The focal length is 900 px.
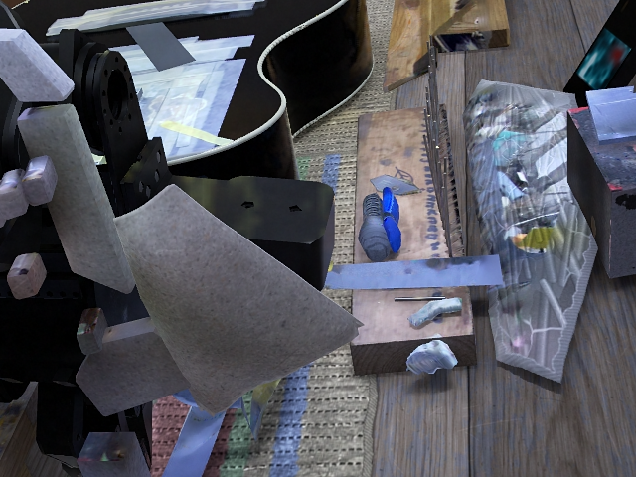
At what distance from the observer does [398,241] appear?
578 mm

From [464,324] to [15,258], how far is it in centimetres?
28.4

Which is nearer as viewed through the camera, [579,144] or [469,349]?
[469,349]

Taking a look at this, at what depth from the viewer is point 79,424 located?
0.409 metres

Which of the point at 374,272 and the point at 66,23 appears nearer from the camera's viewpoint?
the point at 374,272

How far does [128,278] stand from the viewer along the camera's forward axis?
309 millimetres

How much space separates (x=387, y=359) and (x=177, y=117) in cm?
24.0

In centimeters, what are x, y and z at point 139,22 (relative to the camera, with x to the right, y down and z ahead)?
(-16.4, -19.9, 82.5)

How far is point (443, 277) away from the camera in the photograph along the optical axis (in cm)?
54.8

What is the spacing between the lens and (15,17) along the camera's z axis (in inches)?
12.77

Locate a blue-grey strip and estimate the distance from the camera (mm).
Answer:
[374, 272], 559 mm

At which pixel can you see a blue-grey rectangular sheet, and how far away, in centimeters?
[621,118], 57.9 centimeters

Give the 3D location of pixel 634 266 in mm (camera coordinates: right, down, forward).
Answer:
(192, 17, 549)

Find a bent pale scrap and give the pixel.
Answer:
(443,307)

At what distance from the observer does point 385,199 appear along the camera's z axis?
1.972ft

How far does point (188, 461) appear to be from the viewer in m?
0.463

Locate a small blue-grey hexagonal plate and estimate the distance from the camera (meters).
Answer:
(405, 188), 0.646 meters

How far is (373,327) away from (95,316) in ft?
0.801

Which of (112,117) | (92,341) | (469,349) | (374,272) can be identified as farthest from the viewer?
(374,272)

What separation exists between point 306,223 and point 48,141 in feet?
0.383

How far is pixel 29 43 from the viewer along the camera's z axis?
0.883 ft
